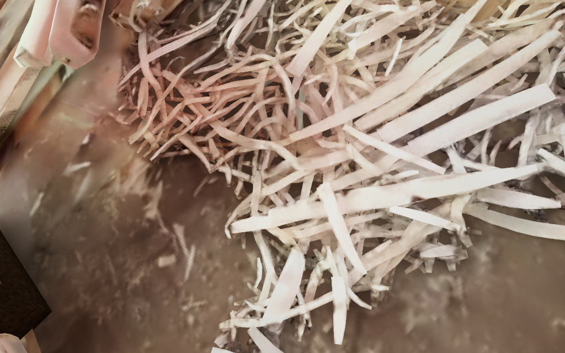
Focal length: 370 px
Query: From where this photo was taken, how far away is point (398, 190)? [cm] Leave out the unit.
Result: 26.5
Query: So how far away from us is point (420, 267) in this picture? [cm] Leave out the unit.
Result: 25.6
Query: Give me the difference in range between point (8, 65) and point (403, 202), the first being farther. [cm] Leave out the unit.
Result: 13.6
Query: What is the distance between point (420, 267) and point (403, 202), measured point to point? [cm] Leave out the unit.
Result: 4.6
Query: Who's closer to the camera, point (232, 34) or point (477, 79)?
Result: point (477, 79)
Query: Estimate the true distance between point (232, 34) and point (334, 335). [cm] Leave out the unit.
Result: 27.1
